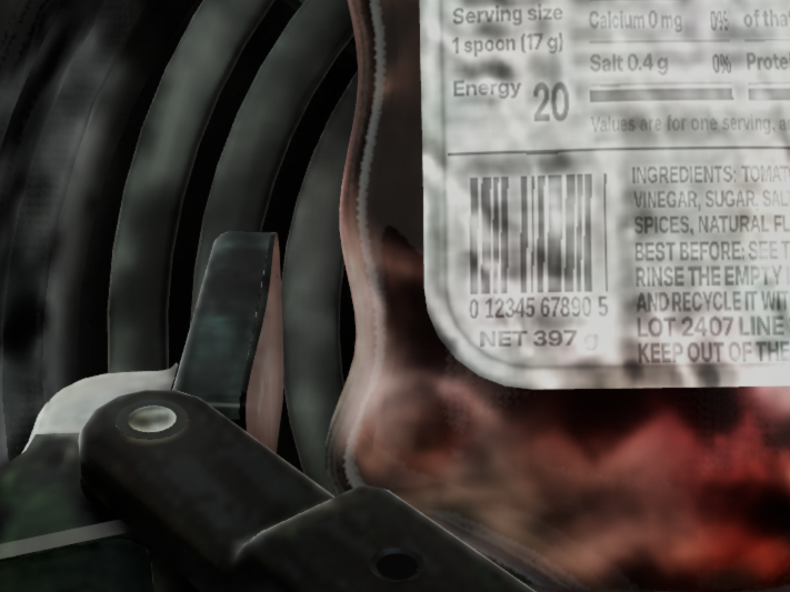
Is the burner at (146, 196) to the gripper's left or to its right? left
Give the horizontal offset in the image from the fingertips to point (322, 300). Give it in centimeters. left 3.9
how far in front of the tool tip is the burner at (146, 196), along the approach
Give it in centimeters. 3.1
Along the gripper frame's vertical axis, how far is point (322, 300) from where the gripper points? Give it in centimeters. down 1.9
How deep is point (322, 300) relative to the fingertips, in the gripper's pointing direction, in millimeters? 24
